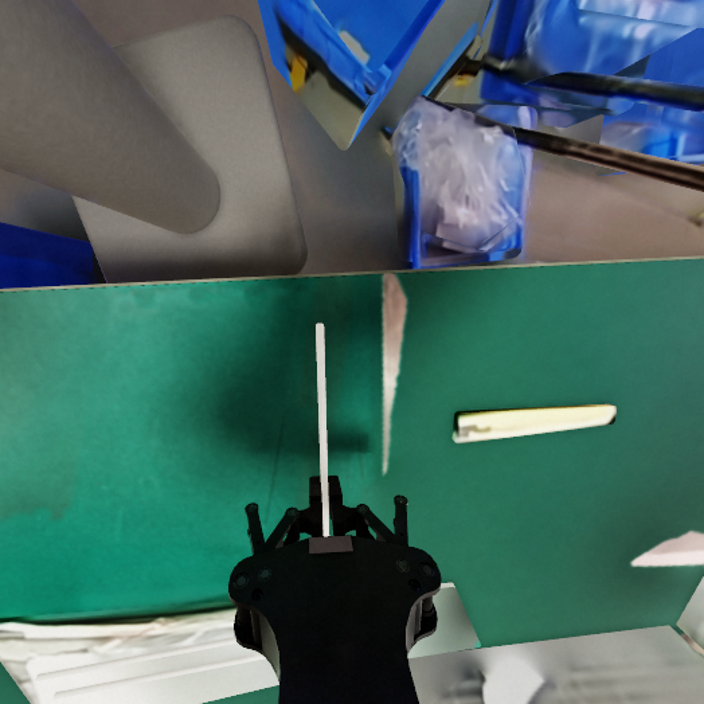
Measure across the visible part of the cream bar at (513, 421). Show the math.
Physical size ≈ 12.9 cm
Opposite edges: (452, 428), (616, 411)
Apparent size = sqrt((616 - 452)^2 + (428 - 411)^2) = 165 px
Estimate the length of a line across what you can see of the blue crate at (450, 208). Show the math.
Physical size ≈ 33.6 cm
Opposite edges: (393, 179), (529, 190)
Apparent size = sqrt((529 - 393)^2 + (190 - 179)^2) = 136 px
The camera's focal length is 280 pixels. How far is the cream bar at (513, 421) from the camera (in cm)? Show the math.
Distance from the camera = focal length * physical size / apparent size = 280 * 12.9 / 165 = 21.9 cm
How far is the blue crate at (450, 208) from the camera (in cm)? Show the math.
Distance from the camera = focal length * physical size / apparent size = 280 * 33.6 / 136 = 69.2 cm
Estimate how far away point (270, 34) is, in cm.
66.7
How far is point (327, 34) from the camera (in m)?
0.48
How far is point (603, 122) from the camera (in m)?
0.83
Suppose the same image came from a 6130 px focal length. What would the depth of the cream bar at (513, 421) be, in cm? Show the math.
Distance from the camera = focal length * physical size / apparent size = 6130 * 12.9 / 165 = 479.3 cm
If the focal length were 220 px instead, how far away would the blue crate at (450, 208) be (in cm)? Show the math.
Distance from the camera = focal length * physical size / apparent size = 220 * 33.6 / 136 = 54.4 cm
